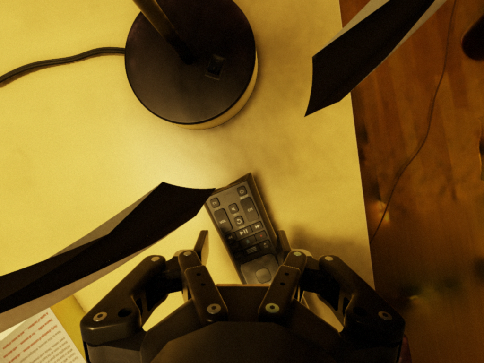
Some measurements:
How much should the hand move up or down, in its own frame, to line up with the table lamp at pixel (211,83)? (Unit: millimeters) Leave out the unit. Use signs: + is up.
+127
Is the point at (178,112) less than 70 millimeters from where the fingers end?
No.
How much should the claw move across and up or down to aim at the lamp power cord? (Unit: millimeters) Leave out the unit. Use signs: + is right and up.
[-222, +151]
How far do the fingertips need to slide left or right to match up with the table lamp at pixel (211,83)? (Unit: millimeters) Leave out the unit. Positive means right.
-27
